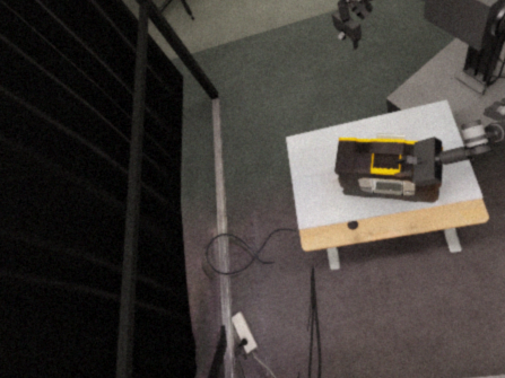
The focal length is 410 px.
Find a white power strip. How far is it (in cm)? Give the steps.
Position in the image: (244, 327)
Endpoints: (234, 316), (251, 352)
Apparent span = √((251 − 234)² + (352 − 316)²) = 40 px
Physical span ≈ 22.0 cm
Depth = focal length × physical span / apparent span = 410 × 22.0 / 40 = 225.5 cm
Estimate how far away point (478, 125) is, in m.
1.243
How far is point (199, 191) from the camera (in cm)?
290.8
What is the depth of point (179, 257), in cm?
259.7
